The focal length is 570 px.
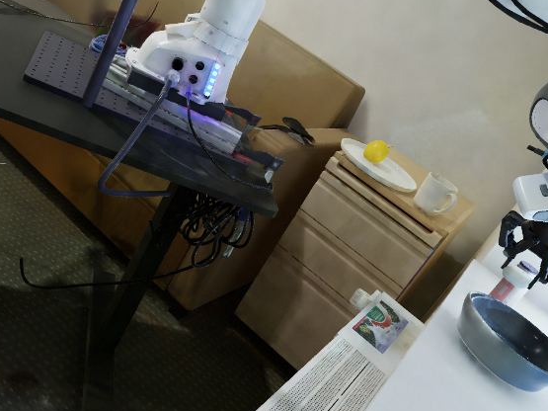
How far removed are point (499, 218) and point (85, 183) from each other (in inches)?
60.44

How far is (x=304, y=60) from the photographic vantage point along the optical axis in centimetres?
216.4

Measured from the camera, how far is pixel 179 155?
1.061 m

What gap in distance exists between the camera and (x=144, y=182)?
1811 millimetres

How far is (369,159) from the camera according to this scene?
1739mm

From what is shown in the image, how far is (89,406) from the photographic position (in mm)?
1319

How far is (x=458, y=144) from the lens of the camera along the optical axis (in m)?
2.234

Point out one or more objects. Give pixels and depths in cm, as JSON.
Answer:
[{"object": "white plate", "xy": [383, 169], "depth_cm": 176.0}, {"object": "white rounded box", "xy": [522, 280], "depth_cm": 92.8}, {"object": "white mug", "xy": [428, 202], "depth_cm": 158.6}, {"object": "dark blue bowl", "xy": [505, 331], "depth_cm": 97.5}, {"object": "wooden drawer cabinet", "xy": [390, 246], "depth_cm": 162.7}]

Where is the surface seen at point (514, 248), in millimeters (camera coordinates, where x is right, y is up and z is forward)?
(381, -68, 915)

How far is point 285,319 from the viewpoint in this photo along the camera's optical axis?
181.9 centimetres

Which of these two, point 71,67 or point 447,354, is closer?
point 447,354

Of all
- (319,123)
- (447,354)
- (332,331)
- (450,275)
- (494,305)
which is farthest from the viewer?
(450,275)

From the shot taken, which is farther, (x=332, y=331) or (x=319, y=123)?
(x=319, y=123)

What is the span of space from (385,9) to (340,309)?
125.3cm

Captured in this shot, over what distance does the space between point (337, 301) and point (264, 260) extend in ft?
1.473

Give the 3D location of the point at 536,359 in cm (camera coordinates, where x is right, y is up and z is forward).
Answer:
(42.5, -24.8, 93.7)

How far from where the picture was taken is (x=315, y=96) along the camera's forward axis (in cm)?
213.2

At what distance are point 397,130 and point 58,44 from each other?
148.8cm
